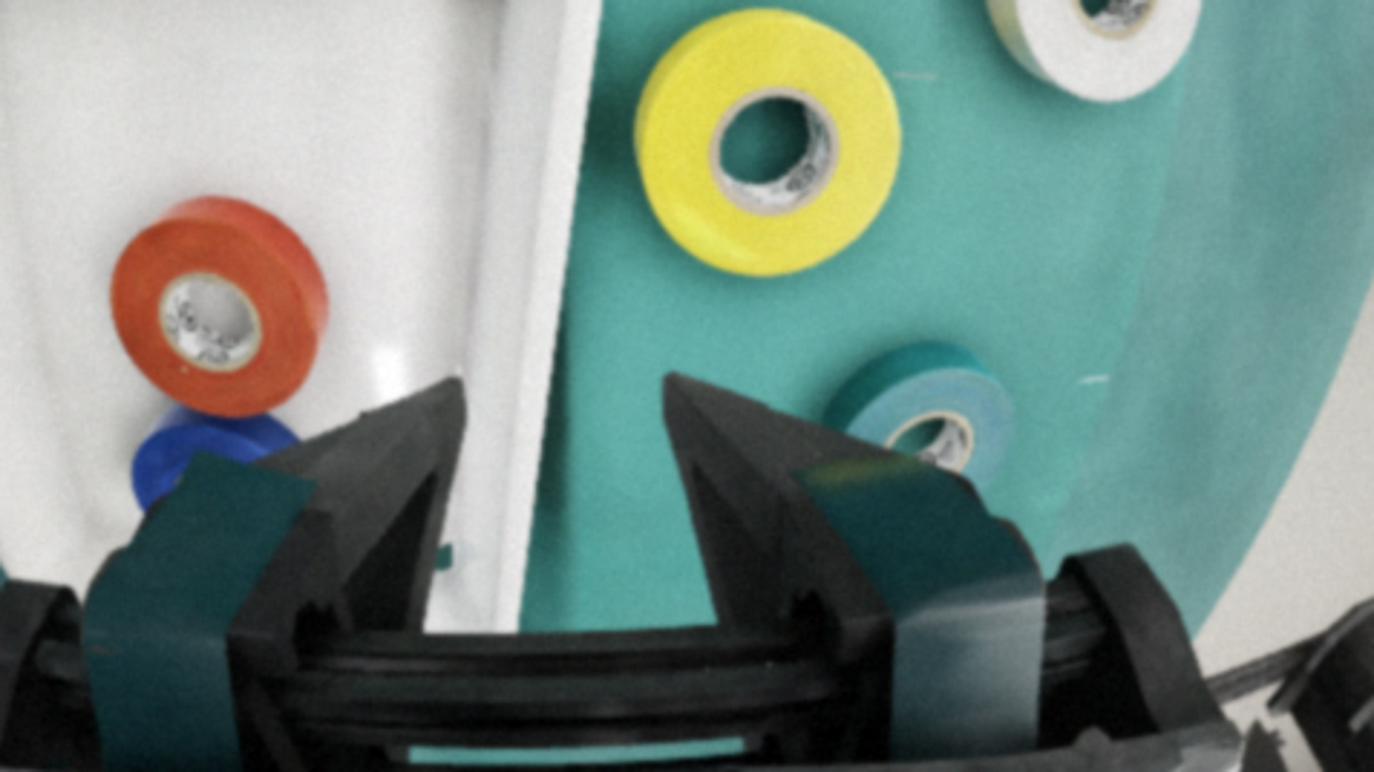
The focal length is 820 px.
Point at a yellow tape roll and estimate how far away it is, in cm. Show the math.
Position in the image: (842, 82)
Endpoints: (706, 261), (823, 26)
Size in pixels = √((823 − 706)² + (261 − 26)²) = 263 px
Physical size ≈ 7.4 cm
Depth = focal length × physical size ÷ size in pixels = 820 × 7.4 ÷ 263 = 23.1 cm
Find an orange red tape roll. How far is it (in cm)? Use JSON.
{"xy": [136, 289], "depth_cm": 24.5}
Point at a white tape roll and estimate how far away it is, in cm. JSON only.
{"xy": [1081, 53], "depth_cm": 20.6}
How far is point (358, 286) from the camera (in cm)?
26.8
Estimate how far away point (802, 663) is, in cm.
8.1
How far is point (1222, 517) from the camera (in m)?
0.357
